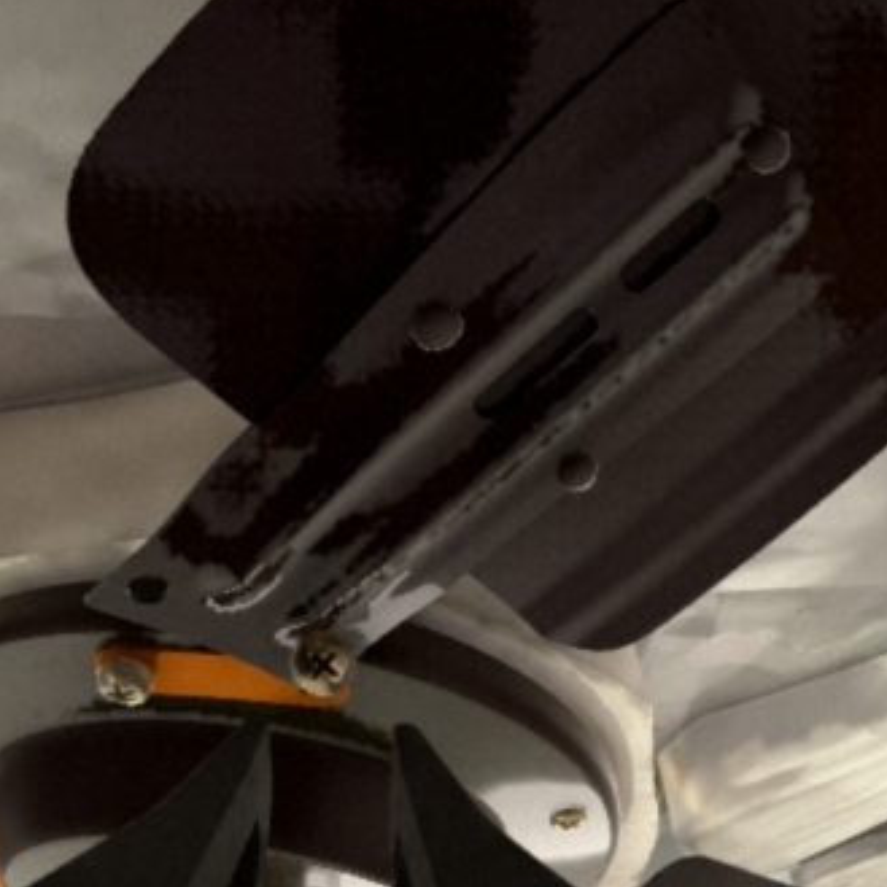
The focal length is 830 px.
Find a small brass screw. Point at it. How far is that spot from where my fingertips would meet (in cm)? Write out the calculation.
Where the fingertips would meet: at (330, 754), depth ≈ 11.6 cm
Small brass screw: at (316, 675), depth ≈ 12.1 cm
Forward = object depth - fingertip depth = 12.1 - 11.6 = 0.5 cm
Right of the fingertips ≈ -0.2 cm
Down from the fingertips ≈ -1.1 cm
Straight-line distance = √(forward² + right² + down²) = √(0.5² + (-0.2)² + (-1.1)²) = 1.2 cm
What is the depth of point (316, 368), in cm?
9.5
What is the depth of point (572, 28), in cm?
7.7
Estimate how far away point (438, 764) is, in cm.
9.6
